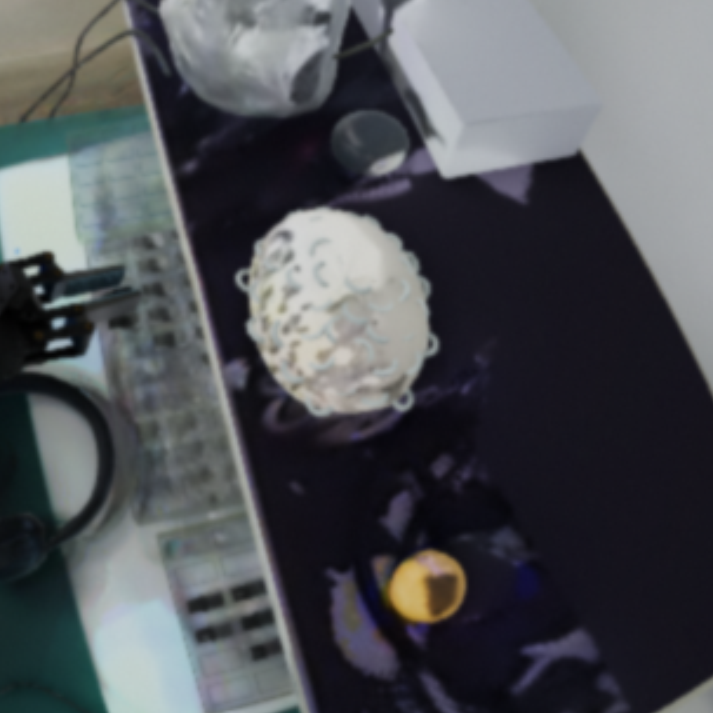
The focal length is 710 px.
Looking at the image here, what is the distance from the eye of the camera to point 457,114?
47.5 centimetres

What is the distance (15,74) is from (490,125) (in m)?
0.875

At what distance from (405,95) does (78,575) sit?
48.3 cm

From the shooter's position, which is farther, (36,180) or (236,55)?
(36,180)

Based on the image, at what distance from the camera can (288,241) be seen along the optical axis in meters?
0.440

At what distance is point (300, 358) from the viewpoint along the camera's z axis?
1.360 feet

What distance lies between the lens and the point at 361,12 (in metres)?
0.581

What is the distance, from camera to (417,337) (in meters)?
0.433

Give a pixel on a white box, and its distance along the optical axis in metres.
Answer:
[481,55], 0.505 metres

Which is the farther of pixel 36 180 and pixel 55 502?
pixel 36 180

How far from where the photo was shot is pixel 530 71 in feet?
1.659

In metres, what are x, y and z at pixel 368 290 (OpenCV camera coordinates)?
(0.007, -0.039, 0.426)

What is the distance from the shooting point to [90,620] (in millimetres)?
544

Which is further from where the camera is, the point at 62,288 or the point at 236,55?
the point at 62,288

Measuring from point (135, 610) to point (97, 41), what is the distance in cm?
121.9

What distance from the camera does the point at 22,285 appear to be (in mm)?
500

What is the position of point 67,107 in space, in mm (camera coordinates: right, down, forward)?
(-438, -374, 971)

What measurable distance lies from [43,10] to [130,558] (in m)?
1.302
